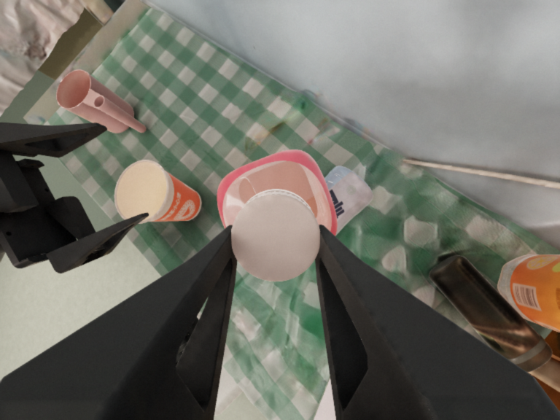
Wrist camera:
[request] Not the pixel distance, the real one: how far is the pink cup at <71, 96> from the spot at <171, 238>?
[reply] 326 mm
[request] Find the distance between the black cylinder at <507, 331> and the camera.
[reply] 271 mm
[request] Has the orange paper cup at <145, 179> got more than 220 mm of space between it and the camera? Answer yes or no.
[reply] Yes
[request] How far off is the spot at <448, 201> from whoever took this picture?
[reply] 337 mm
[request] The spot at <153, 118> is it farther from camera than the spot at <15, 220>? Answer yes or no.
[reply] Yes
